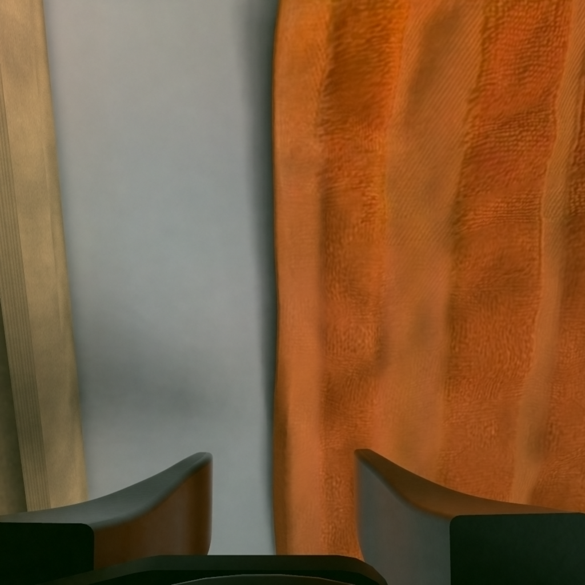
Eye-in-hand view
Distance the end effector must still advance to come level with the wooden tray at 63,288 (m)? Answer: around 0.026m
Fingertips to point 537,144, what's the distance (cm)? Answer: around 13.5cm
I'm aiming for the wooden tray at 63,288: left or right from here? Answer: left
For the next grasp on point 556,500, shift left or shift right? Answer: right
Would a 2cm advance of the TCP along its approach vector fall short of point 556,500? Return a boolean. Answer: true
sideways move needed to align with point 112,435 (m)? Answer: 0.069m left
